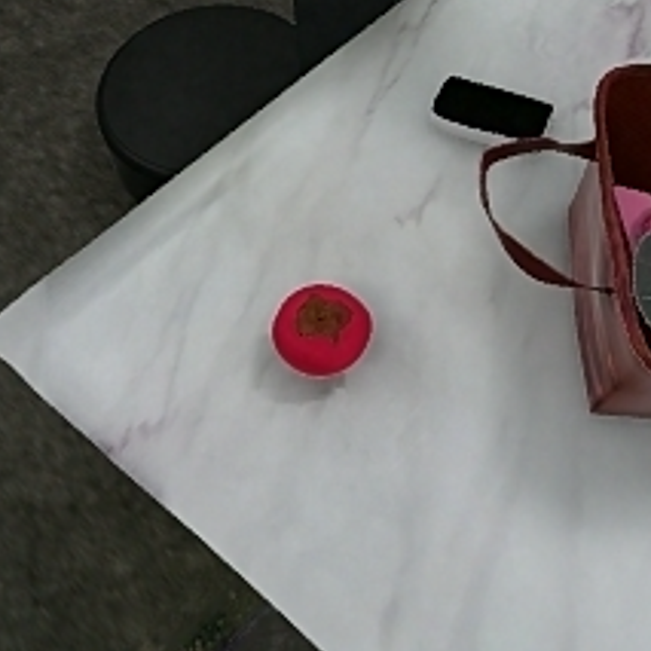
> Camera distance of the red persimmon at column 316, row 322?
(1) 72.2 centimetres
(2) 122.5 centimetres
(1) 72.2 centimetres
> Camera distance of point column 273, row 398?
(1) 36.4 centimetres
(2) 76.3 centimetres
(2) 76.3 centimetres
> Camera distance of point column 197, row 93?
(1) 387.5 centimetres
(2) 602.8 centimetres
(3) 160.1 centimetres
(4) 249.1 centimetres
(3) 160.1 centimetres
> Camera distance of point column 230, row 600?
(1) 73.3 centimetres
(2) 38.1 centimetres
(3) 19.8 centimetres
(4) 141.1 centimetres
(4) 141.1 centimetres
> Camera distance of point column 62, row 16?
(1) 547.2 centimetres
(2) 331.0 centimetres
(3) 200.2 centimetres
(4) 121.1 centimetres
(3) 200.2 centimetres
